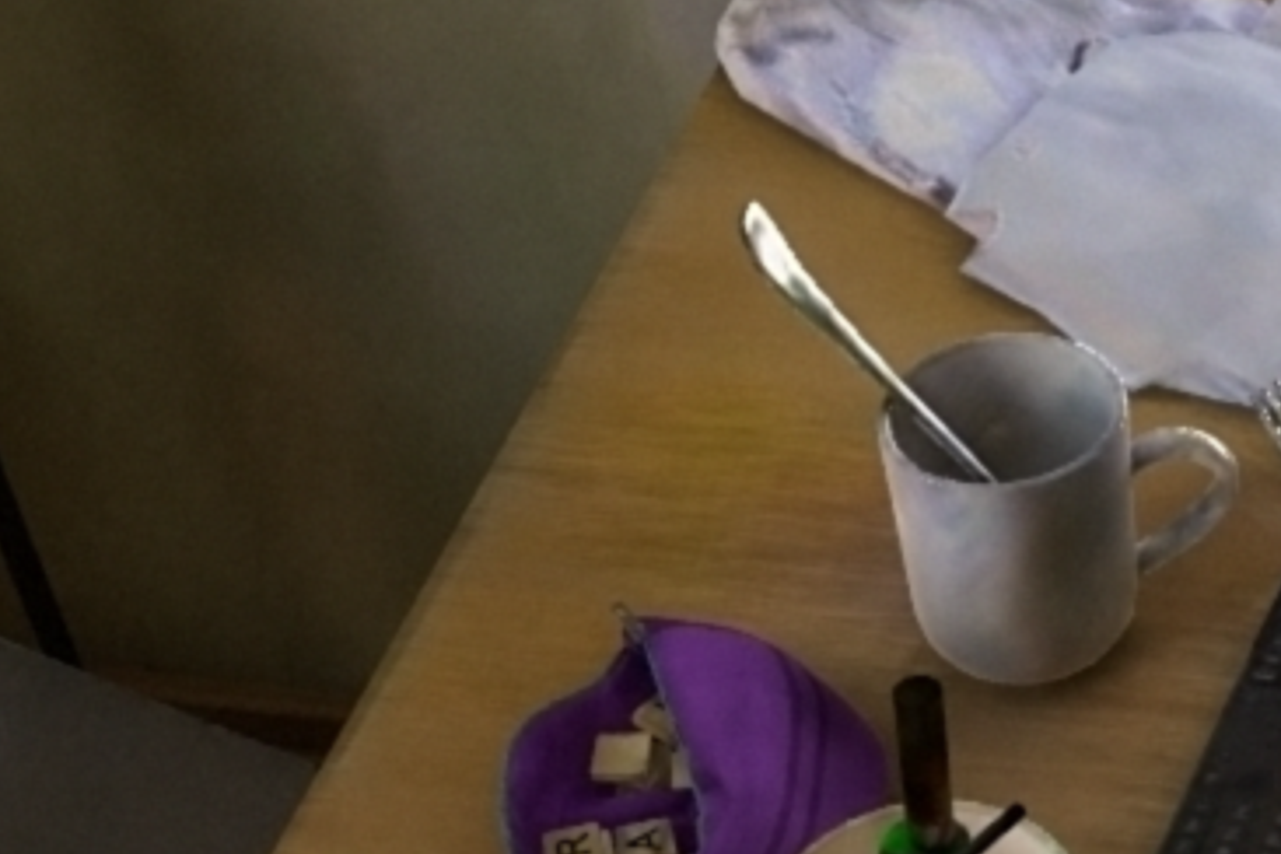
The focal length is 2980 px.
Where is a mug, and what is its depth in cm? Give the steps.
Location: (1062, 565)
Endpoints: (917, 614), (1119, 379)
Span in pixels = √((1119 - 917)² + (614 - 379)²) = 310 px
Physical span ≈ 10.9 cm
Depth = focal length × physical span / span in pixels = 2980 × 10.9 / 310 = 104.8 cm
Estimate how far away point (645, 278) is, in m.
1.251
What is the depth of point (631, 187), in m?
1.730
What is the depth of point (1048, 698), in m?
1.036
